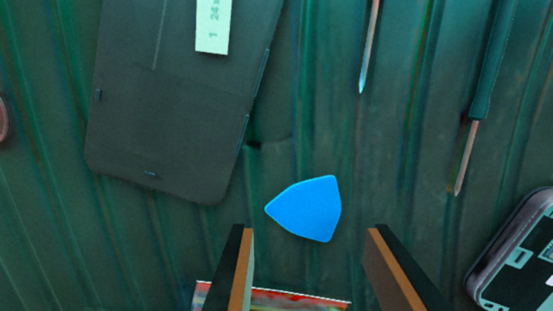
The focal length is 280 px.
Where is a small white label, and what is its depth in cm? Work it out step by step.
Position in the image: (211, 16)
Edges: (196, 25), (229, 27)
Size in the image = √((229 - 196)² + (27 - 25)²) = 33 px
Real size ≈ 1.1 cm
Depth = focal length × real size / size in the image = 280 × 1.1 / 33 = 9.3 cm
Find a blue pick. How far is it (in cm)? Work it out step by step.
Position in the image: (316, 212)
Edges: (274, 219), (341, 205)
Size in the image = √((341 - 274)² + (219 - 205)²) = 68 px
Real size ≈ 2.8 cm
Depth = focal length × real size / size in the image = 280 × 2.8 / 68 = 11.5 cm
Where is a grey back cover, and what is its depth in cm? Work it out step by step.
Position in the image: (145, 128)
Edges: (95, 59), (253, 105)
Size in the image = √((253 - 95)² + (105 - 59)²) = 165 px
Real size ≈ 5.7 cm
Depth = focal length × real size / size in the image = 280 × 5.7 / 165 = 9.7 cm
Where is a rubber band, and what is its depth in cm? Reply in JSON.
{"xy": [7, 123], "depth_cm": 10.5}
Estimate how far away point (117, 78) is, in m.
0.100
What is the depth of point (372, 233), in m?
0.088
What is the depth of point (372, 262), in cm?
8.6
